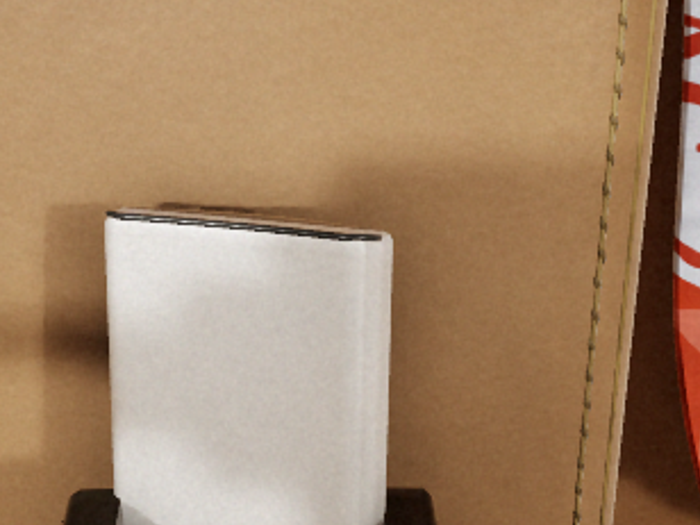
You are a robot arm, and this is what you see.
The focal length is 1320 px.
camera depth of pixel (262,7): 5.7 inches
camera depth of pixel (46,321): 6.3 inches
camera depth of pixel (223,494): 5.9 inches
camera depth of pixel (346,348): 5.5 inches
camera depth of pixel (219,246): 5.5 inches
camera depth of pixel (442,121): 6.0 inches
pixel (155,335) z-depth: 5.7 inches
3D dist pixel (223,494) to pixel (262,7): 2.1 inches
